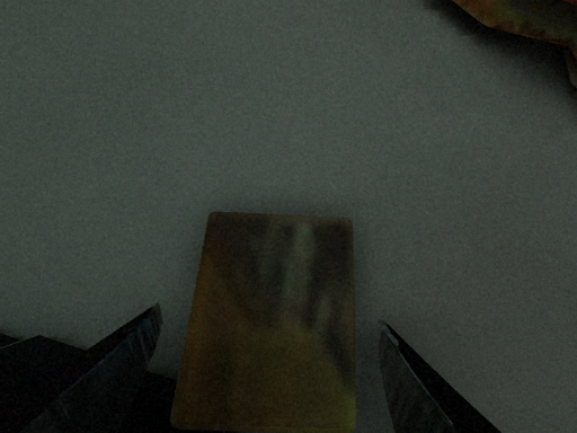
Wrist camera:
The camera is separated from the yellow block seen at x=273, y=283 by 0.093 m.
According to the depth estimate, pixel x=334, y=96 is 0.136 m from the camera.
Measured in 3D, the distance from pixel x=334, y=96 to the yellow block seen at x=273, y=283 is 0.107 m.
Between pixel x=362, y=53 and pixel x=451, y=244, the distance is 0.116 m.
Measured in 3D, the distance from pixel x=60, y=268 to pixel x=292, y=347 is 0.125 m.
